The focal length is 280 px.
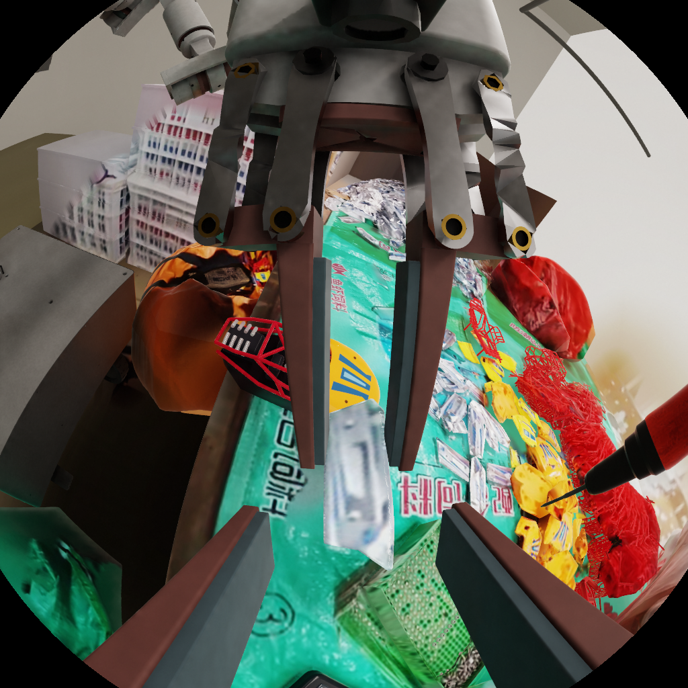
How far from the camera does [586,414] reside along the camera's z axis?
0.359 metres

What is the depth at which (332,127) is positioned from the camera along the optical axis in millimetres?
60

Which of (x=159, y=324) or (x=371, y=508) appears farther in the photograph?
(x=159, y=324)

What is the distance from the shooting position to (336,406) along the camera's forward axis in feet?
0.597

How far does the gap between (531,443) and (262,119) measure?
387 mm

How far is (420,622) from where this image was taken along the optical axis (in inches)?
4.54

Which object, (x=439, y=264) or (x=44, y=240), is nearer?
(x=439, y=264)

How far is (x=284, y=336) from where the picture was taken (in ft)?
0.226

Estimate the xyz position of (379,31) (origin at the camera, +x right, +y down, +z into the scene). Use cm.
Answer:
(0.7, -6.3, 3.1)

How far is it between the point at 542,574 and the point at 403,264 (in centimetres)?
7.5

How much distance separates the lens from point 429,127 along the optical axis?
50 mm

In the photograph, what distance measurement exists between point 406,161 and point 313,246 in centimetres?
4.6

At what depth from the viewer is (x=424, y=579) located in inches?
5.50

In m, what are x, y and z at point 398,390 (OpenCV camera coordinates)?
(0.014, 0.012, 0.073)

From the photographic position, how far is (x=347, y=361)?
0.668 feet

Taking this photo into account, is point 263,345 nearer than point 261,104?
No

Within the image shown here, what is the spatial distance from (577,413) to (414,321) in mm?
473
